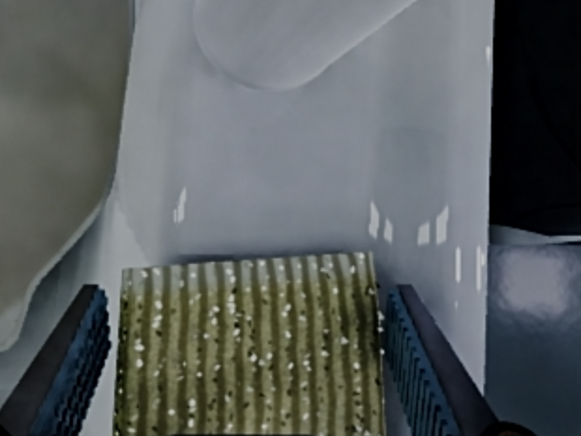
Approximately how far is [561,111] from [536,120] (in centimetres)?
2.5

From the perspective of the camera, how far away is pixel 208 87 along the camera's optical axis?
0.202 m

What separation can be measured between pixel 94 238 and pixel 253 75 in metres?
0.182

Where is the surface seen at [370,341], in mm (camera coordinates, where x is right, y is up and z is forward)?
(24, -38, 196)

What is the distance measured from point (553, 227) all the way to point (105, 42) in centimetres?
49.3

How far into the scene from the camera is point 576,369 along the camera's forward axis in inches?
31.90

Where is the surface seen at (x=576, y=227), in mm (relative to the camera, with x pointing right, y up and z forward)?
(283, -6, 620)

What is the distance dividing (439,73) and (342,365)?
10.1 cm

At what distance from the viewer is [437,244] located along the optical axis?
200 millimetres

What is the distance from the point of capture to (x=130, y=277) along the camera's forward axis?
0.592ft

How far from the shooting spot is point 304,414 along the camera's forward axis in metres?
0.191

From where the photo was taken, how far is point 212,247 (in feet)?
0.663

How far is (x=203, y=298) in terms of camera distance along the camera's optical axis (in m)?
0.184

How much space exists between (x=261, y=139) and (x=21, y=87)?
193 mm

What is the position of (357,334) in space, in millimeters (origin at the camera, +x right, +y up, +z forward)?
(20, -35, 195)

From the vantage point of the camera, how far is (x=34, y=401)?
0.137 meters

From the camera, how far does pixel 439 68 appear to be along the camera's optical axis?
0.202 m
